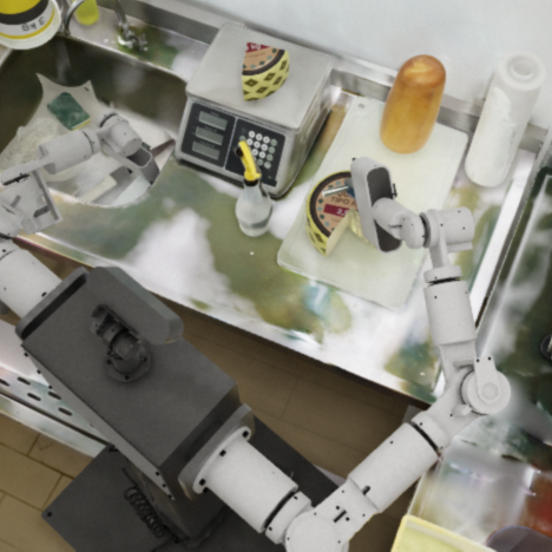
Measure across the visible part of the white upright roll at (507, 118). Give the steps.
Physical size ≈ 10.2 cm
Edge pixels: (482, 111), (527, 125)
Size in the image = sqrt((527 - 482)^2 + (125 - 111)^2) = 47 px
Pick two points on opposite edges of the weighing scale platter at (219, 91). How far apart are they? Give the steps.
Physical size ≈ 29.1 cm
Edge pixels: (203, 56), (317, 97)
Size in the image = sqrt((317 - 203)^2 + (97 - 56)^2) = 121 px
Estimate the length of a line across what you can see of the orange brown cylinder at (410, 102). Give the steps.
Physical size ≈ 12.0 cm
Edge pixels: (388, 96), (438, 111)
Size in the image = sqrt((438 - 388)^2 + (111 - 96)^2) = 52 px
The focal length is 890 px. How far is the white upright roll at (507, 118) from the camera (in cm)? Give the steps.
Depth = focal length * physical size / size in the image = 890 * 10.2 / 47 = 193.1 cm
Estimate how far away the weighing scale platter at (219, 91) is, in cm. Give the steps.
Depth = focal length * physical size / size in the image = 890 * 29.1 / 121 = 214.0 cm
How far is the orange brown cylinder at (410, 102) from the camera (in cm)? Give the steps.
Depth = focal length * physical size / size in the image = 890 * 12.0 / 52 = 205.4 cm
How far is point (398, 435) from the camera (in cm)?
132.1
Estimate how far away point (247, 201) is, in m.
1.969
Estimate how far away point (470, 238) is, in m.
1.440
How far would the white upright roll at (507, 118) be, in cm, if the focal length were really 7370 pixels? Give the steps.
Depth = focal length * physical size / size in the image = 7370 * 10.2 / 47 = 1599.4 cm
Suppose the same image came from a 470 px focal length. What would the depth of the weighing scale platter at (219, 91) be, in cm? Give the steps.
Depth = focal length * physical size / size in the image = 470 * 29.1 / 121 = 113.0 cm
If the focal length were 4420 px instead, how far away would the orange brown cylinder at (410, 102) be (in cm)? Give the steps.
Depth = focal length * physical size / size in the image = 4420 * 12.0 / 52 = 1020.0 cm
